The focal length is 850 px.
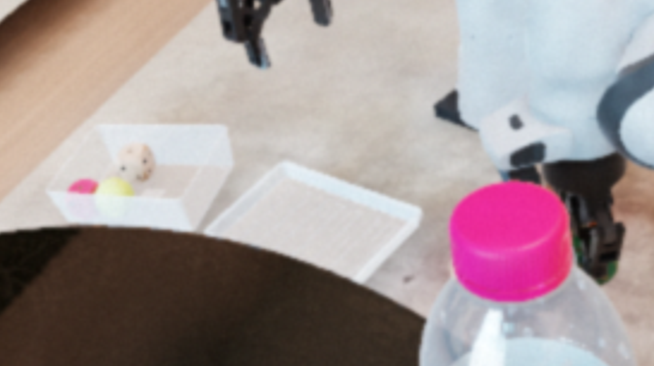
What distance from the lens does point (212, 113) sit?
148.7 centimetres

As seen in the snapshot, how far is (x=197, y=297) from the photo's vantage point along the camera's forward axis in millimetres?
536

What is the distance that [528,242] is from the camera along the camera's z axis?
0.23 m

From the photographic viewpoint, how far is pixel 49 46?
187.7 centimetres

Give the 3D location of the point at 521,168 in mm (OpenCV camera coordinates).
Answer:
(173, -11, 838)

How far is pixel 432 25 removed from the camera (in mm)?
1541

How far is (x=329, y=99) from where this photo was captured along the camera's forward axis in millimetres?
1438

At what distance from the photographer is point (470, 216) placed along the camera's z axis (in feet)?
0.78

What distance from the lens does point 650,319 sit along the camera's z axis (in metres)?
0.98

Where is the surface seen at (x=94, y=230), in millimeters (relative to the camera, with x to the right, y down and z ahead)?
(-173, 35, 613)

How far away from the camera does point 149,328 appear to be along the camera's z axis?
0.52m
